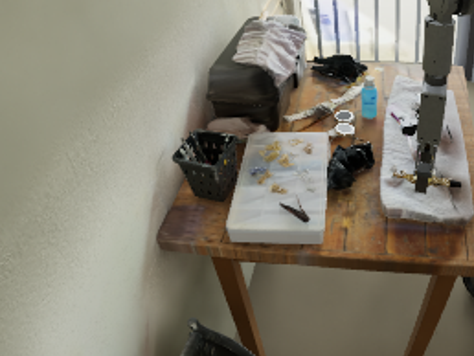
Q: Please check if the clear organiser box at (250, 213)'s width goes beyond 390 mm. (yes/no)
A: no
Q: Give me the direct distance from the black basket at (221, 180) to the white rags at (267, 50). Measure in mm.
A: about 343 mm
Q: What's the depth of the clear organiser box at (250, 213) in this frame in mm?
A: about 808 mm
